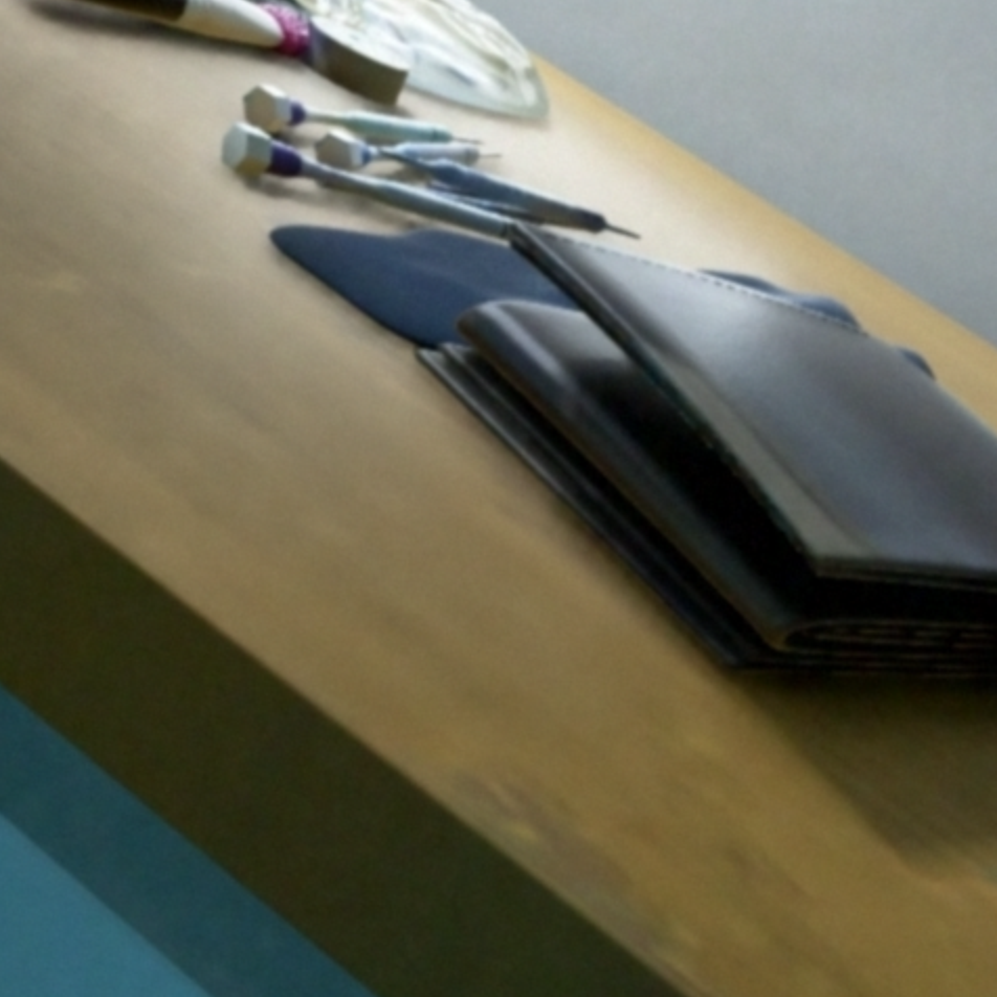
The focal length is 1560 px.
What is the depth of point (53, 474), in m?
0.175
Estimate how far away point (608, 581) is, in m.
0.229
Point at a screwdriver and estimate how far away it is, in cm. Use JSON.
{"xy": [252, 153], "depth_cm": 30.4}
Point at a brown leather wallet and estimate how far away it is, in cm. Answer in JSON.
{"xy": [698, 378], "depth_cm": 22.3}
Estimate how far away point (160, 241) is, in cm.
25.4
